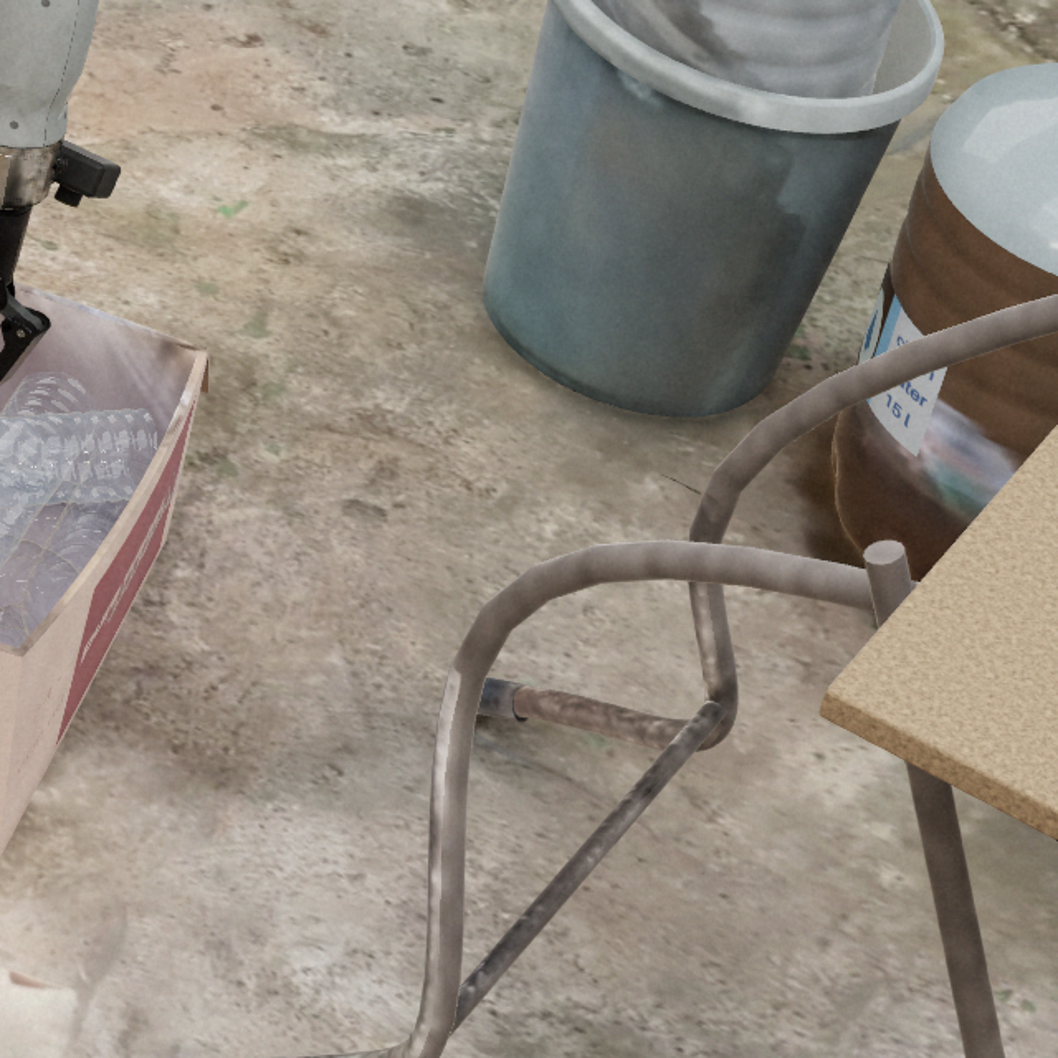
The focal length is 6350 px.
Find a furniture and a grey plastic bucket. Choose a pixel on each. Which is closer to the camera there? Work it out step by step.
Furniture: at (959, 681), depth ≈ 338.8 cm
Grey plastic bucket: at (637, 298), depth ≈ 469.7 cm
Depths: 338.8 < 469.7
Closer: furniture
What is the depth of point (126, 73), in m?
5.015
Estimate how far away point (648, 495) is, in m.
4.688
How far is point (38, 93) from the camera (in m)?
3.996
